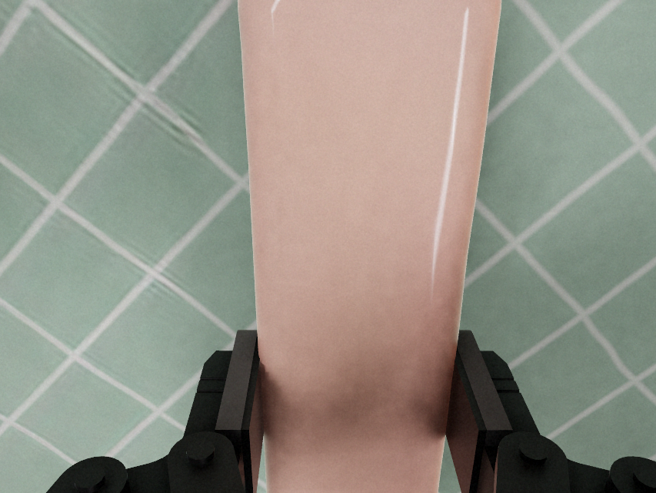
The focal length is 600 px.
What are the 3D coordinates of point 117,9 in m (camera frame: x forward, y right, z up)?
(0.166, -0.059, 0.066)

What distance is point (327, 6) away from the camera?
0.097m

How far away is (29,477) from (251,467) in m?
0.178

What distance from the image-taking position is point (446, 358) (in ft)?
0.430

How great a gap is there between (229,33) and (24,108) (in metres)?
0.067

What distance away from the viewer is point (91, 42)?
0.170m

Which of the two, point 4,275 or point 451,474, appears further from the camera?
point 451,474

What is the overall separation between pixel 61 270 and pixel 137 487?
0.118 meters

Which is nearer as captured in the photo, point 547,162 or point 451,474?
point 547,162

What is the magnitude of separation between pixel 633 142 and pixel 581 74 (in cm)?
2.8

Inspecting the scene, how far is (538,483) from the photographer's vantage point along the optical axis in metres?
0.103

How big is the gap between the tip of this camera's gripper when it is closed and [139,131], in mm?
98

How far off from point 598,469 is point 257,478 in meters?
0.069

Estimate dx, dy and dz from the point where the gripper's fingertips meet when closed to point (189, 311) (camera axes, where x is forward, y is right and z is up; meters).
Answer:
(0.064, -0.056, 0.008)

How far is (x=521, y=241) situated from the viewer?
0.198 metres

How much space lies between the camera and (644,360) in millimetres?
219

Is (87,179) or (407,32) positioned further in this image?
(87,179)

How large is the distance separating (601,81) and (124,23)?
0.138 meters

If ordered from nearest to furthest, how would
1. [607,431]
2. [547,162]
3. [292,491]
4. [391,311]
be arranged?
1. [391,311]
2. [292,491]
3. [547,162]
4. [607,431]

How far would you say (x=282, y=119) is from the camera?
0.106 meters

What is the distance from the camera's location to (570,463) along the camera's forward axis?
0.114 meters

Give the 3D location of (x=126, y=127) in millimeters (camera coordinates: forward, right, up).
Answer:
(181, -61, 36)

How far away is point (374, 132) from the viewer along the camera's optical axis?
0.350ft

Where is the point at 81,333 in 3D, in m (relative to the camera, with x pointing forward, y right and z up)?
(0.216, -0.090, -0.032)

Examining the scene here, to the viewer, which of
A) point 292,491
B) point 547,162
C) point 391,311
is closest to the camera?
point 391,311

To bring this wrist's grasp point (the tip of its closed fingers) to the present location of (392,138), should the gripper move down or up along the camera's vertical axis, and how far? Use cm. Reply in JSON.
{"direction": "up", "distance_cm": 5.0}

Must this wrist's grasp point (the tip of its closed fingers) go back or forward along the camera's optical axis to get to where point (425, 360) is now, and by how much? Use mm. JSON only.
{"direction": "back", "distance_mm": 20}
